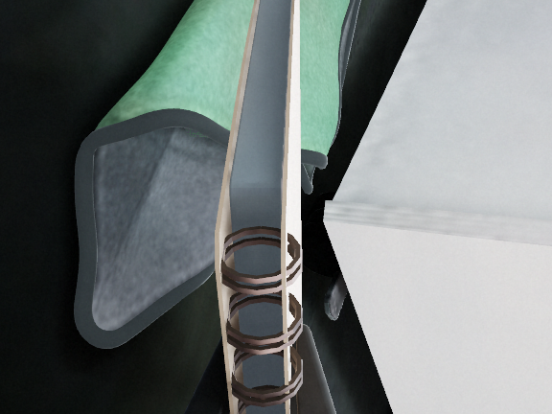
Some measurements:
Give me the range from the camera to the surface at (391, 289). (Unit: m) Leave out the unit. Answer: 0.389
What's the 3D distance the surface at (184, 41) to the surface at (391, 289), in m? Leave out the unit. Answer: 0.186
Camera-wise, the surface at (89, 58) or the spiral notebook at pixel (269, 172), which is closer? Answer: spiral notebook at pixel (269, 172)
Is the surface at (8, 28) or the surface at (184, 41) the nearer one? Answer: surface at (8, 28)
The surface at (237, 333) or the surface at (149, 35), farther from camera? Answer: surface at (149, 35)
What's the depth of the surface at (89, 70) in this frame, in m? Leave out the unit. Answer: 0.262
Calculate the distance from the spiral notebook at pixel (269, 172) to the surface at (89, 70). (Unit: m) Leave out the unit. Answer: 0.193
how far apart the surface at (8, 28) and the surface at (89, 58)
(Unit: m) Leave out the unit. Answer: 0.037
